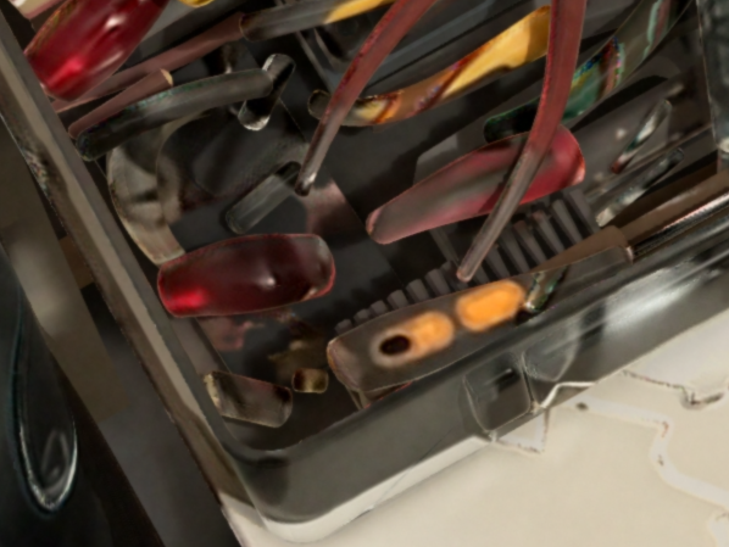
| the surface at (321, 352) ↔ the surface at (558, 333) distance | 0.1 m |
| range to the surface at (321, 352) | 1.4 m |
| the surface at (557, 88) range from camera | 1.4 m |
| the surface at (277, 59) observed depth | 1.5 m |
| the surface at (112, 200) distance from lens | 1.4 m |
